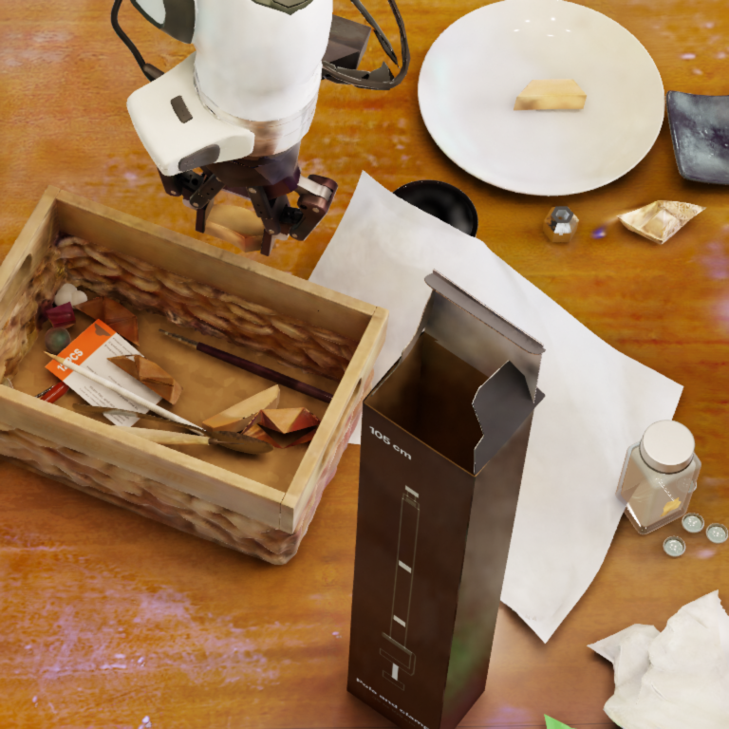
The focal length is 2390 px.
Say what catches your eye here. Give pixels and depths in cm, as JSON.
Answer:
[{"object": "tall black cardboard box", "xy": [420, 592], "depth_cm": 161.9}, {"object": "wooden block", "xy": [552, 89], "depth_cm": 211.8}, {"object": "folded angular block", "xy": [294, 418], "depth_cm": 193.0}, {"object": "grey-green stone", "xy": [52, 340], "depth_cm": 196.9}, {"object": "dark pen", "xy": [297, 387], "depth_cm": 196.5}, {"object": "white plate", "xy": [532, 33], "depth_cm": 217.0}]

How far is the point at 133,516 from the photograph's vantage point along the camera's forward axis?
191.2 cm

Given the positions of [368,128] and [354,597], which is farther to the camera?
[368,128]

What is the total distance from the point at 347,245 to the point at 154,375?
0.192 m

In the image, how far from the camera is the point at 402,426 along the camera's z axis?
1576 millimetres

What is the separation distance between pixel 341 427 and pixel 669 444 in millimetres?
255

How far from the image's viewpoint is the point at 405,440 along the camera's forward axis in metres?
1.470

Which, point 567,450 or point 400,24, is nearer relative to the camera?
point 400,24

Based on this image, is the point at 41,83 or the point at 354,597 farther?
the point at 41,83

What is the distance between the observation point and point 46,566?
1887 millimetres

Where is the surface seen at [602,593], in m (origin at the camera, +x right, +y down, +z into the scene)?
(0.189, 0.182, 1.892)

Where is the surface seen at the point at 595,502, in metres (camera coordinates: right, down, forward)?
(0.187, 0.112, 1.929)

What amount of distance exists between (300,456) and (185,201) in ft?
0.802

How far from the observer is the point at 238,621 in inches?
73.54

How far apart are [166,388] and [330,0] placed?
19.19 inches

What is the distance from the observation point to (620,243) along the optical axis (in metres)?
2.067

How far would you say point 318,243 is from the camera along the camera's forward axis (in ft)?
6.743

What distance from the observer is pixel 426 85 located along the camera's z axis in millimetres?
2119
